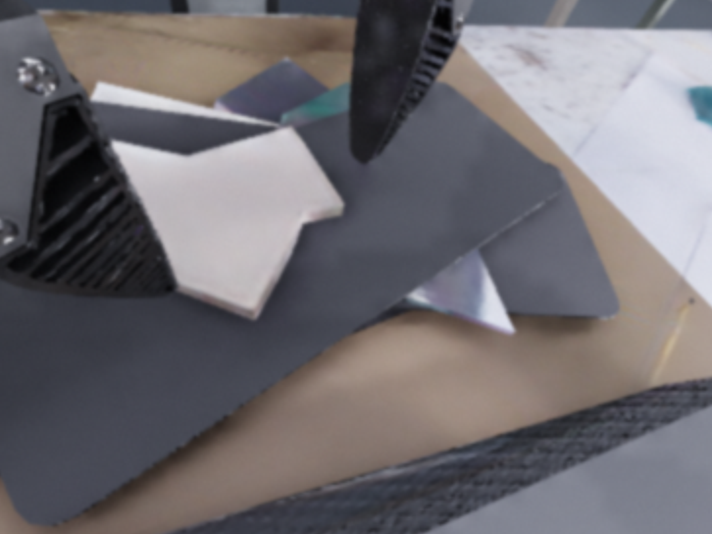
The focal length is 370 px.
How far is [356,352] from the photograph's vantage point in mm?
161

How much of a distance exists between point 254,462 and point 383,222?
0.394 ft

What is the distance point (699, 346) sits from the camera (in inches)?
7.97

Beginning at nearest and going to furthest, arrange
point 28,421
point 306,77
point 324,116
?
1. point 28,421
2. point 324,116
3. point 306,77

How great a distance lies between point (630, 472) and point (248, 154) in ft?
0.64

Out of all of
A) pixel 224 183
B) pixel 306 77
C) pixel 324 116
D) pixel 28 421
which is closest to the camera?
pixel 28 421

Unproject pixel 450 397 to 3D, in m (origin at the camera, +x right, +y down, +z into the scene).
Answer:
(0.041, 0.061, 0.156)

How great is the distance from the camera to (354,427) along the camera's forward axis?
140 millimetres

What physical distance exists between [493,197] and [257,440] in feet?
0.56

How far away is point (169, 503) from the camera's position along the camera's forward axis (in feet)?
0.38

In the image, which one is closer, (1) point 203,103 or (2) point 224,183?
(2) point 224,183

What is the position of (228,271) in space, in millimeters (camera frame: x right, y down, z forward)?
(-50, 5, 144)

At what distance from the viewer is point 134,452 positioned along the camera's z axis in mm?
108

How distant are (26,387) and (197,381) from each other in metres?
0.05

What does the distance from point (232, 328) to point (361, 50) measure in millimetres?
111

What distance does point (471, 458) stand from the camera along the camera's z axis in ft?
0.41

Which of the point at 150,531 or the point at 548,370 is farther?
the point at 548,370

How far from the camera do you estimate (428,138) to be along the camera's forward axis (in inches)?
9.10

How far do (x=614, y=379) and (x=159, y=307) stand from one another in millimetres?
213

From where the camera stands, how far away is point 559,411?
0.529 ft

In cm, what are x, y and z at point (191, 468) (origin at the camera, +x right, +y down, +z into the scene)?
(-5.9, 7.3, 12.2)

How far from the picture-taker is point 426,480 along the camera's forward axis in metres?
0.12
